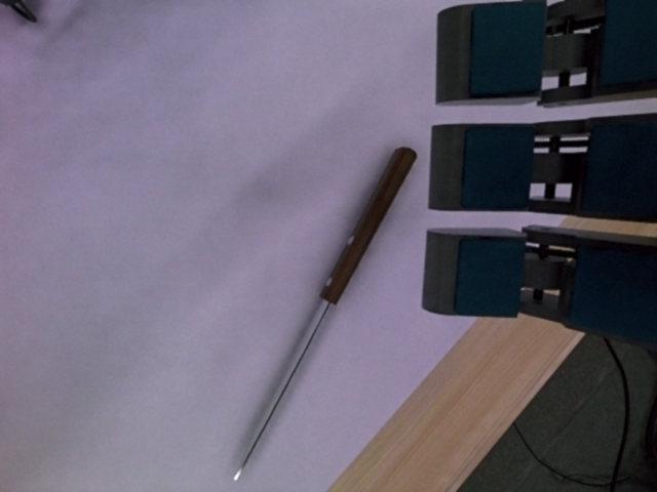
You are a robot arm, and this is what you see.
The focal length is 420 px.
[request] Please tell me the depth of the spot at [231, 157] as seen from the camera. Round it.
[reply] roughly 23 cm
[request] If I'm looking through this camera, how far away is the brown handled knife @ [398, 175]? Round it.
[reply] roughly 24 cm
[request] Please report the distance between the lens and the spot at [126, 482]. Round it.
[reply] roughly 22 cm
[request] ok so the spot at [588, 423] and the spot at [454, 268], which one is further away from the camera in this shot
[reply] the spot at [588, 423]
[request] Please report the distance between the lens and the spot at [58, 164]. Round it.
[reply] roughly 21 cm
